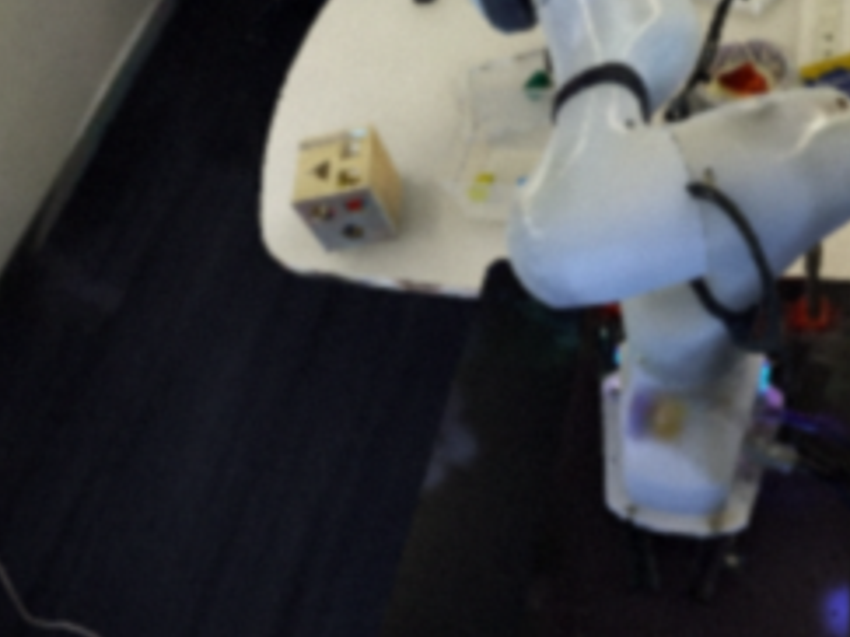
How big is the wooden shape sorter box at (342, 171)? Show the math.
True size ~ 19.2 cm
Edges: (334, 133), (357, 244)
Apparent size = sqrt((357 - 334)**2 + (244 - 133)**2) = 113 px
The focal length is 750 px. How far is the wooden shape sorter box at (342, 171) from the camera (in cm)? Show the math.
Depth = focal length * true size / apparent size = 750 * 19.2 / 113 = 127.4 cm
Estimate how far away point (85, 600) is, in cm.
205.7
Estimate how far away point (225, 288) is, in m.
2.452
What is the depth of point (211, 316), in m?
2.413
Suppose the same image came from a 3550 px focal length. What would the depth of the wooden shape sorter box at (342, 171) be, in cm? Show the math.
Depth = focal length * true size / apparent size = 3550 * 19.2 / 113 = 603.2 cm
